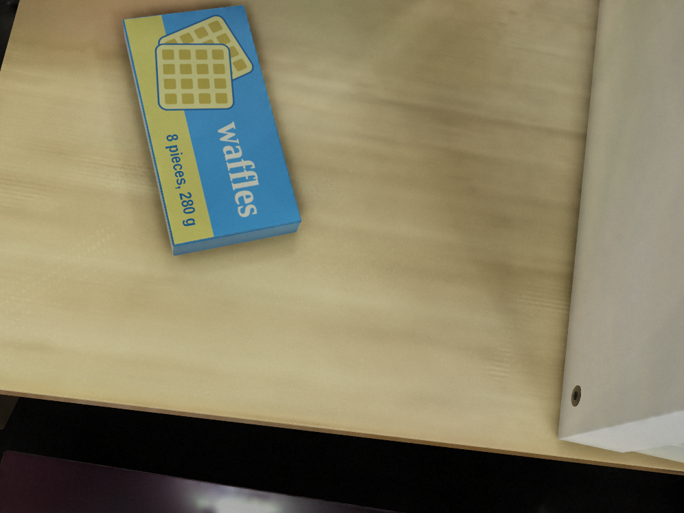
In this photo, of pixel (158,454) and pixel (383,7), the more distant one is pixel (158,454).
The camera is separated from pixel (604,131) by 46 centimetres.
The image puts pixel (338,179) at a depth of 46 centimetres.
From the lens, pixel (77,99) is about 45 centimetres away.
